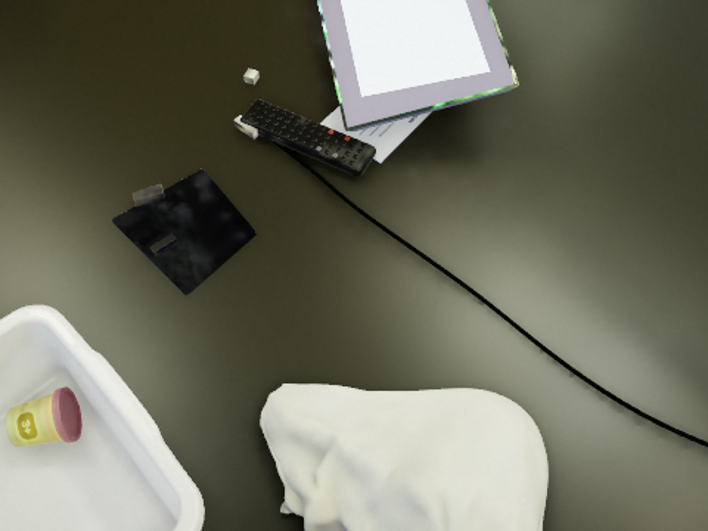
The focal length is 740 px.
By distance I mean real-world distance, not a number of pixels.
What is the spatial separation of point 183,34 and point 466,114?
39.3 cm

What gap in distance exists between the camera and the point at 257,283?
2.598 ft

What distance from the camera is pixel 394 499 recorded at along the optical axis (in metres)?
0.616

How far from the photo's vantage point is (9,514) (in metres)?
0.663

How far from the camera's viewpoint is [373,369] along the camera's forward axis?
0.744 metres

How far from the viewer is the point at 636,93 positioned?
0.932 meters

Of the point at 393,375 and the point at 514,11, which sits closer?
the point at 393,375

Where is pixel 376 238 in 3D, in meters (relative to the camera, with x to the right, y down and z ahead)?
(0.025, -0.030, 0.823)

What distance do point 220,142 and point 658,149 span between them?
519 mm

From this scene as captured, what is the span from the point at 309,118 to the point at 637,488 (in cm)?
54.3

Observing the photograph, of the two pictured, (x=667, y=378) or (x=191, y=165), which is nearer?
(x=667, y=378)

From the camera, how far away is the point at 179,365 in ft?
2.440

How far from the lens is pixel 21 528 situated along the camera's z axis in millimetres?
657

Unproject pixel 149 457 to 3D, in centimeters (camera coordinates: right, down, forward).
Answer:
(-16.7, 15.7, 59.5)

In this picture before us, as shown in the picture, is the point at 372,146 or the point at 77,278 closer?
the point at 77,278

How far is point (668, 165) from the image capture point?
87.6cm

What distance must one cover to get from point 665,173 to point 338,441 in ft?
1.653
